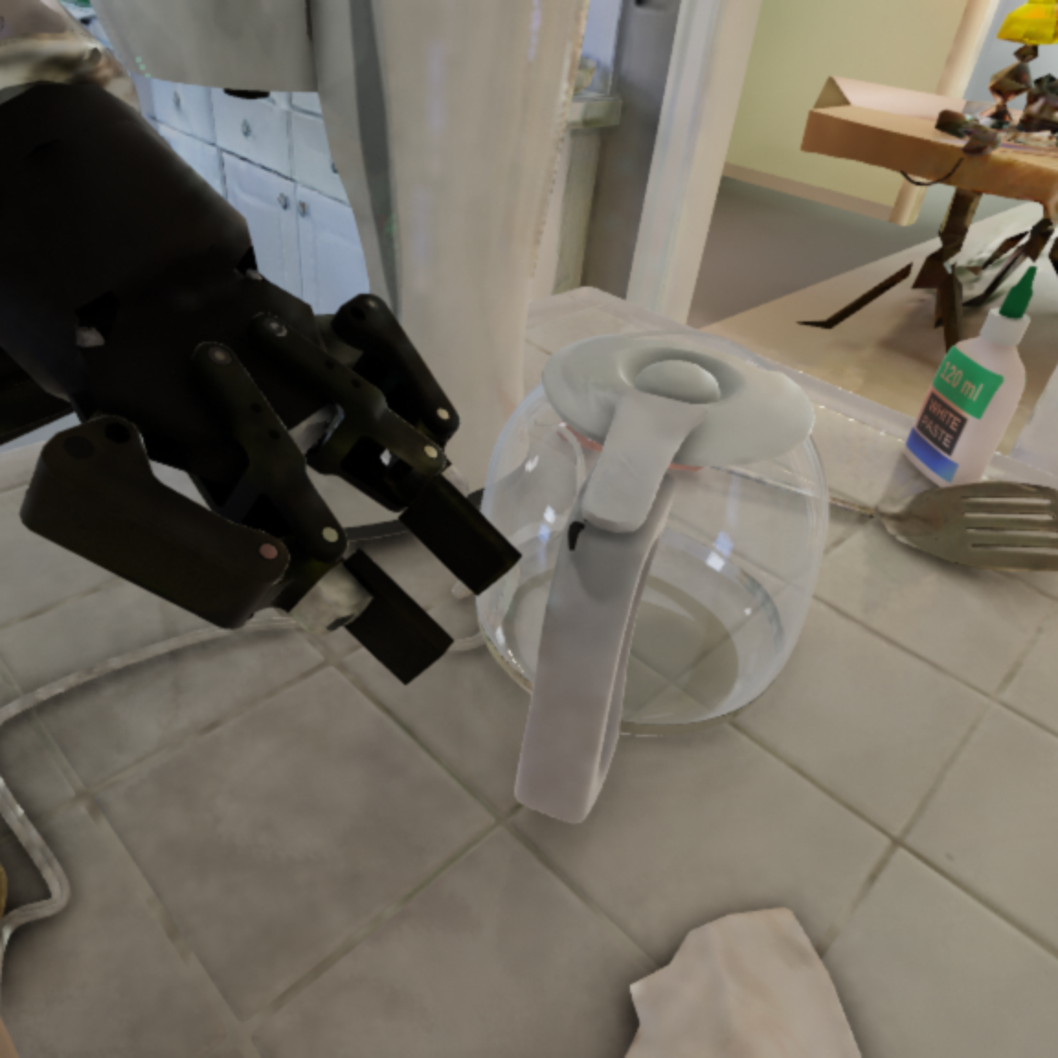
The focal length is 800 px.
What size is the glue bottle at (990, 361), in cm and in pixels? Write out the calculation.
Physical size ≈ 14.3 cm
Endpoints: (931, 481), (1037, 268)
Apparent size = √((1037 - 931)² + (481 - 268)²) = 238 px
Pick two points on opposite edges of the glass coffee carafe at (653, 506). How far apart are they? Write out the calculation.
Physical size ≈ 16.8 cm
Endpoints: (644, 736), (661, 330)
Apparent size = √((661 - 644)² + (736 - 330)²) = 406 px
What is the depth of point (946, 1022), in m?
0.263
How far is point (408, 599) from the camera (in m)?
0.217
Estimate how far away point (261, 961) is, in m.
0.259
